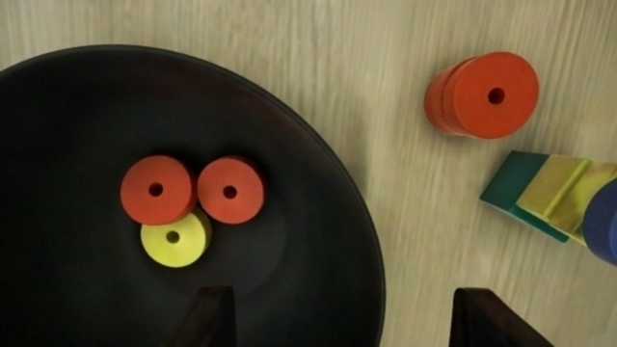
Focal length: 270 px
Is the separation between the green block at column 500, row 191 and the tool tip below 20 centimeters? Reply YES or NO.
YES.
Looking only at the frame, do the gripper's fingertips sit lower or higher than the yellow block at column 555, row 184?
Lower.
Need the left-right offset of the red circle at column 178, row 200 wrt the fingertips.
7.3 centimeters to the left.
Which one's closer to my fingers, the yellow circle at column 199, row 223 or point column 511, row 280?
The yellow circle at column 199, row 223.
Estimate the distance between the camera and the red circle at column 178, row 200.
13.5 centimeters.
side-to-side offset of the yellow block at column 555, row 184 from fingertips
9.6 centimeters to the right.
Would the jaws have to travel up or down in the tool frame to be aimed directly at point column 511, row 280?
Down.
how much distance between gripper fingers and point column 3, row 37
21.6 centimeters.
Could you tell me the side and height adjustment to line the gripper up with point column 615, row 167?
10.4 centimeters to the right, 3.2 centimeters up.
